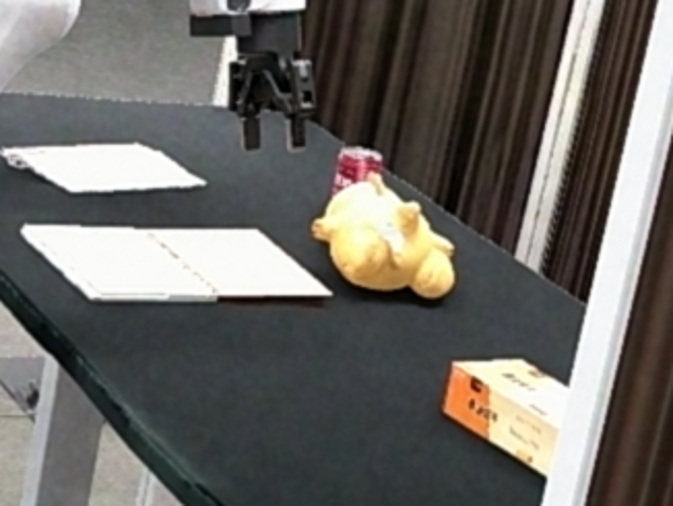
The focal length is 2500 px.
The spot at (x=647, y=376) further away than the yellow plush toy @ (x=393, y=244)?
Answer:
no
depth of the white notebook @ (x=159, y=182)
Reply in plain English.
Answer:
About 3.07m from the camera.
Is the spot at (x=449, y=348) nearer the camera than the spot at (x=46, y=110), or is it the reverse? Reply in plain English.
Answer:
The nearer one is the spot at (x=449, y=348).
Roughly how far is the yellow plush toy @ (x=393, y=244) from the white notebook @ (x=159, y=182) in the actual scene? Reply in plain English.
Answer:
Looks like 0.43m.
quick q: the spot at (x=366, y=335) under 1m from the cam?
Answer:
no
